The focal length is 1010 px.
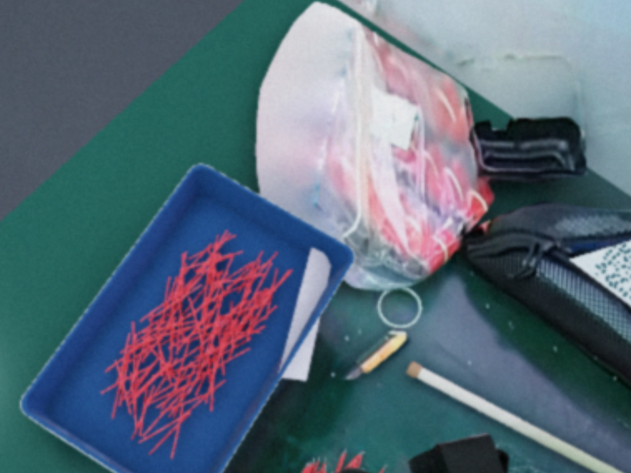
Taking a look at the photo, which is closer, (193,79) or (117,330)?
(117,330)

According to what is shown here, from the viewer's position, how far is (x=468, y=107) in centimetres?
104.6

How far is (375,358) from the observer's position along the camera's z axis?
0.930 meters

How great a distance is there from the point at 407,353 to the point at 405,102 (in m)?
0.256

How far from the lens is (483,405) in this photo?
921mm

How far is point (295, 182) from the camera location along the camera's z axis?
968 millimetres

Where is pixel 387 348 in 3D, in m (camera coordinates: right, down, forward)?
(0.066, 0.104, 0.936)

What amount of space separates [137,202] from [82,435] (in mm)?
248

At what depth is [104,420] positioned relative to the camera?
83.6cm

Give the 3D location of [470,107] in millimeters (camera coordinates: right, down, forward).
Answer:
(157, -131, 1047)

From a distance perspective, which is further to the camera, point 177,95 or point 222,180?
point 177,95

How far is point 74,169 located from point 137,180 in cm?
6.3

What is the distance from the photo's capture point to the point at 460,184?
0.995 meters

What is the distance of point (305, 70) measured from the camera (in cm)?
103.3

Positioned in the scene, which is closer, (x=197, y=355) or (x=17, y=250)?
(x=197, y=355)

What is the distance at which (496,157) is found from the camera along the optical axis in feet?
3.271

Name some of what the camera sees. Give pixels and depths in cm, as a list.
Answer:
- yellow utility knife (380,345): 93.6 cm
- black case (538,164): 100.2 cm

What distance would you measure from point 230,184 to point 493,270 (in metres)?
0.262
